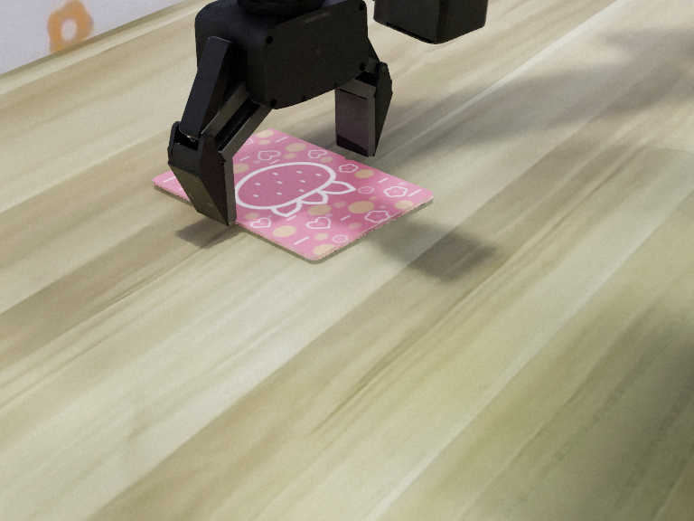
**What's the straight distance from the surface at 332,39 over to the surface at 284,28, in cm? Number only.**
3.9

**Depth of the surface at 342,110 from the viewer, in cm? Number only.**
71.3

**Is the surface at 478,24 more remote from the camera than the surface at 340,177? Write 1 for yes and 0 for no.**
0

